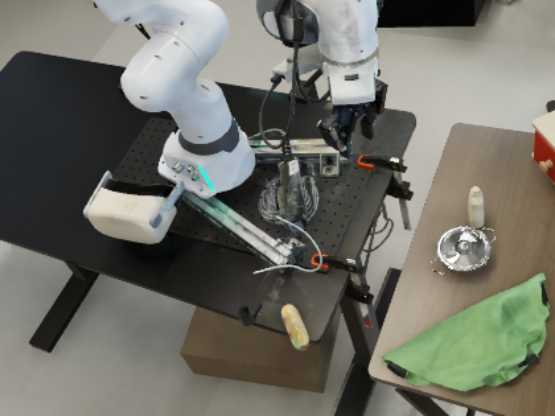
Q: depth of the green cloth at column 445, row 358
Report lengths in metres. Just the number.
A: 1.38
Q: Camera-to-surface at column 505, row 40 range? Report lengths in metres. Just the number.
A: 2.83
Q: quick check: the surface at column 124, row 127 or the silver pot lid at column 455, row 254 closer to cam?
A: silver pot lid at column 455, row 254
Q: Estimate the camera's range to the toy loaf at column 303, row 341. Report lengths in metres. Just the number.
A: 1.44
